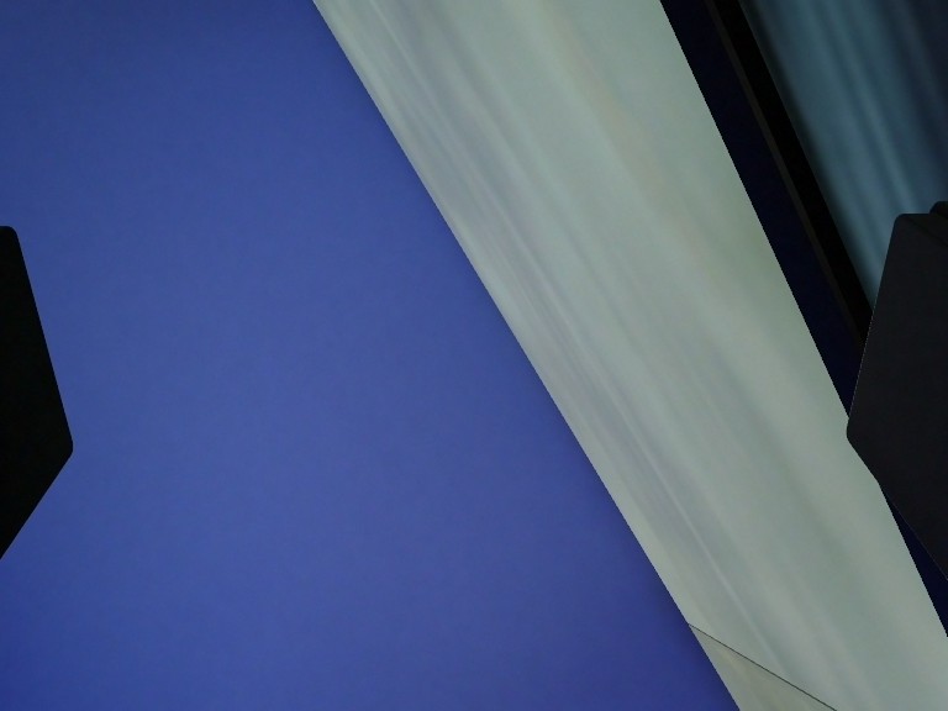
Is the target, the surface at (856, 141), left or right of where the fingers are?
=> right
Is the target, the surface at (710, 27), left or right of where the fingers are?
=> right
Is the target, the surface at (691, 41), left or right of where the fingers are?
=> right
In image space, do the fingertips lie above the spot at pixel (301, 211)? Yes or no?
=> no
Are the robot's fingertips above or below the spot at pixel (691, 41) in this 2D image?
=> below
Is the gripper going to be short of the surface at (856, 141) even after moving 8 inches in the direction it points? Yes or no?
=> no
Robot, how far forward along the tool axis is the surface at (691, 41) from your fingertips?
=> 0.129 metres
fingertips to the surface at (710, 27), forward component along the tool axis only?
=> 0.121 metres
